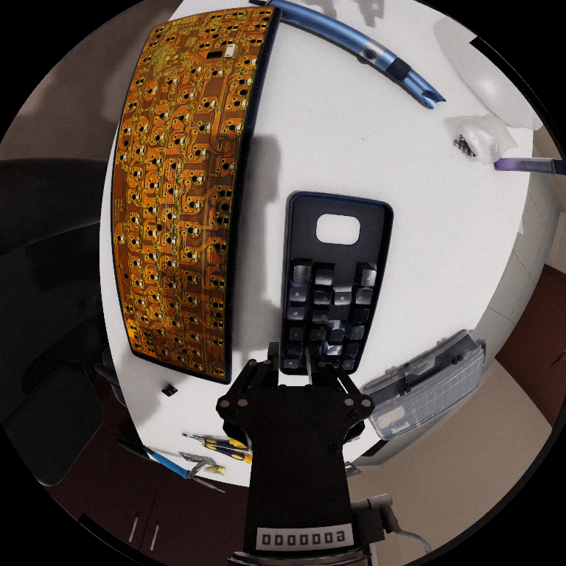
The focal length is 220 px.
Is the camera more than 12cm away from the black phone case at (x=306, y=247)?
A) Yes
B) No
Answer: A
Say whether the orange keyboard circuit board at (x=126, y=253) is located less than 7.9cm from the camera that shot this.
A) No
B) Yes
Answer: A
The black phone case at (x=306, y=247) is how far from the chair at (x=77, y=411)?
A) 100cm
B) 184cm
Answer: A
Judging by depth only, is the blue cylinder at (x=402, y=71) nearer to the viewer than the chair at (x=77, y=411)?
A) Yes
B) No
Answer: A
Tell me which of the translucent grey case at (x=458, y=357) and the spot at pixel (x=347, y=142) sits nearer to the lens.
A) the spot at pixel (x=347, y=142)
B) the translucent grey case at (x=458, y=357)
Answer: A
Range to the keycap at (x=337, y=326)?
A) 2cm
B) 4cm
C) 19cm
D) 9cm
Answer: C
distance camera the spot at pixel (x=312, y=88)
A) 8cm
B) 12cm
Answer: B
